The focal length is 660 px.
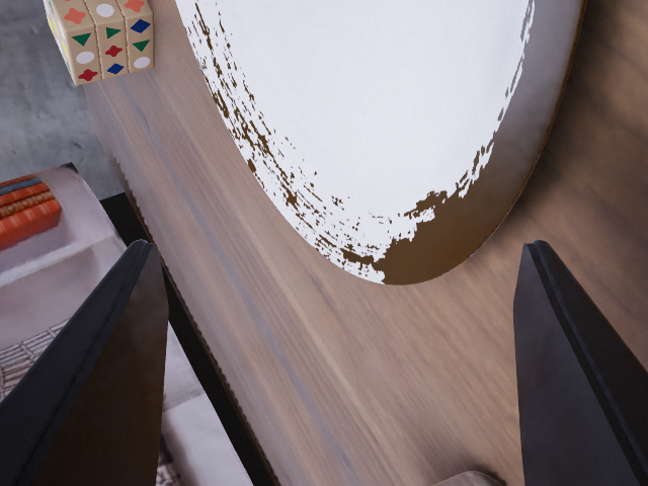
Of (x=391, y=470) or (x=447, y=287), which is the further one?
(x=391, y=470)

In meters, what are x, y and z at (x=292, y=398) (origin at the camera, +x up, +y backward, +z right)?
(-0.107, -0.457, -0.022)

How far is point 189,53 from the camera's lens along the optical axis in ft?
1.279

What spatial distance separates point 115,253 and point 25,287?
0.326 ft

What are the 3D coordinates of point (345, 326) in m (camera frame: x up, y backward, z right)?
(-0.040, -0.314, 0.010)

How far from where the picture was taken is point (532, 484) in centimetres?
8.1

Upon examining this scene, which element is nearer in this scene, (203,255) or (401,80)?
(401,80)

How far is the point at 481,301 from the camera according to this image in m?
0.201

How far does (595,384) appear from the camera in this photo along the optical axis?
0.205 ft

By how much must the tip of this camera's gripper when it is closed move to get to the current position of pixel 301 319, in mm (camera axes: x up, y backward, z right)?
(-39, -286, -15)

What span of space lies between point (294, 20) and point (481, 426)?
161mm

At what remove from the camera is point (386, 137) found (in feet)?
0.704

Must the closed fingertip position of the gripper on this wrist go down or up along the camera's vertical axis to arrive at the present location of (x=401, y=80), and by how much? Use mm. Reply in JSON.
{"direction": "up", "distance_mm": 53}

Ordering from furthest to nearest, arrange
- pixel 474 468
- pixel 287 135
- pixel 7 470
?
1. pixel 287 135
2. pixel 474 468
3. pixel 7 470

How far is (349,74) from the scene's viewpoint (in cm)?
22.2

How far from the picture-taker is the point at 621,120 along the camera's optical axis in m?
0.132

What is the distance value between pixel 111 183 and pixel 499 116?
3.151ft

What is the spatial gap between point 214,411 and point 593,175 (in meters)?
0.551

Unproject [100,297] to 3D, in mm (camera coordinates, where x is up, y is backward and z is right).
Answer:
(-6, -75, -25)

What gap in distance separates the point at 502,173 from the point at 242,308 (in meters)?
0.367

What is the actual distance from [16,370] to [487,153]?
0.643 m

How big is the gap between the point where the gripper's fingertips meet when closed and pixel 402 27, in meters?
0.119

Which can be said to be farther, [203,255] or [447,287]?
[203,255]

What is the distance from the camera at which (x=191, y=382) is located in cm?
65.9

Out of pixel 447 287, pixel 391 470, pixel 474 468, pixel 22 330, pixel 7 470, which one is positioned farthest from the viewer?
pixel 22 330

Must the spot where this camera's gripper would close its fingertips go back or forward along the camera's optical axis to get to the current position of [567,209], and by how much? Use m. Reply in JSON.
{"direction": "forward", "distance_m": 0.066}

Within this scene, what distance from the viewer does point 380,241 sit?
0.225 metres
